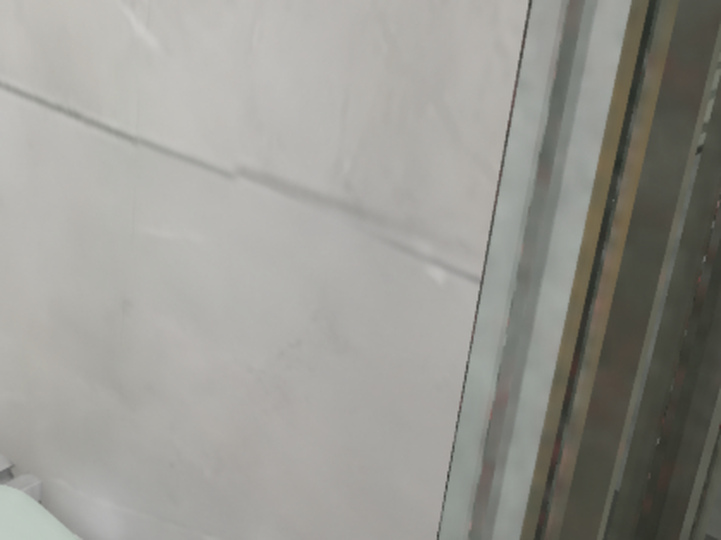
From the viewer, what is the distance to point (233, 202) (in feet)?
1.719

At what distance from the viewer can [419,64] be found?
460 mm

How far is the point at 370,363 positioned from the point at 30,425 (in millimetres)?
200

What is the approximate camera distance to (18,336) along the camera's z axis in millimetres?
625

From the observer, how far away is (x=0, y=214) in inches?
23.88

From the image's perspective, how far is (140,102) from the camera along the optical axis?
53.7cm

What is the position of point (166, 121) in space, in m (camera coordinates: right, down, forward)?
(-0.069, -0.053, 0.532)

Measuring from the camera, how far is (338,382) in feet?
1.705

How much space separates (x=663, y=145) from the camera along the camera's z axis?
0.571 m

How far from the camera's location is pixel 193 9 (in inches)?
20.00

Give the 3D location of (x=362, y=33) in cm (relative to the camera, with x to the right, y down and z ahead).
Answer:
(0.0, -7.3, 46.9)

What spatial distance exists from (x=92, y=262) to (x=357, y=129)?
0.149 metres

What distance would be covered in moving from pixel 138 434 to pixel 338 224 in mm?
150

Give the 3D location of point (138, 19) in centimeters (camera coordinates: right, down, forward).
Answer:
(-7.8, -8.8, 52.5)

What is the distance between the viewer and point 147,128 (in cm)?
53.9
